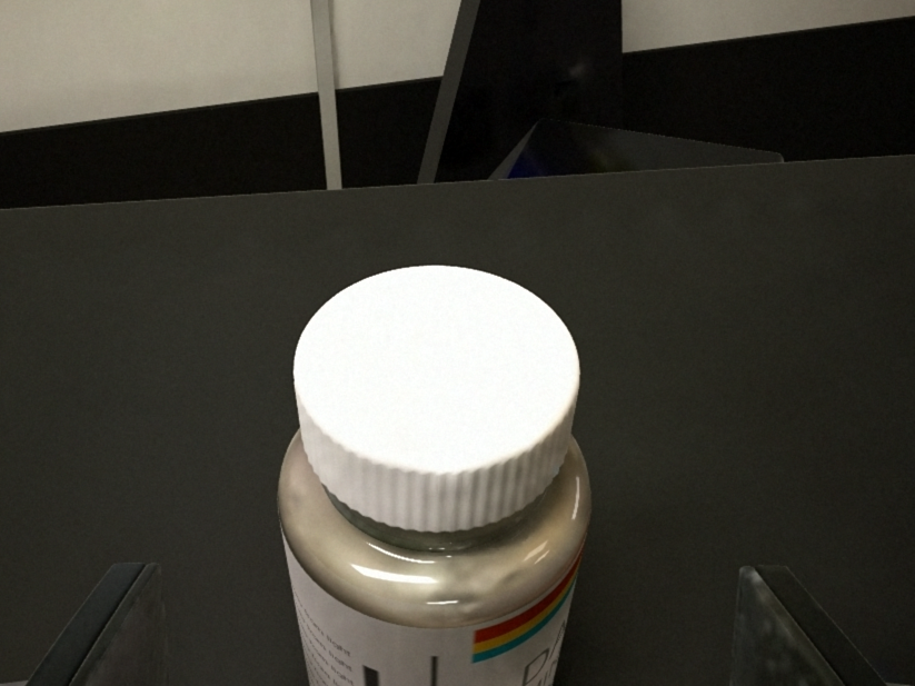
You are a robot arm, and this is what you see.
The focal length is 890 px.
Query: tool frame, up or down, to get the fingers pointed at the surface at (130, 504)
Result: down
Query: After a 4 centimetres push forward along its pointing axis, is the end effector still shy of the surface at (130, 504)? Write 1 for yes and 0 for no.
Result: 1
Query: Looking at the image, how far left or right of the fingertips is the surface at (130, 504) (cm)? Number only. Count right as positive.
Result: -8.1
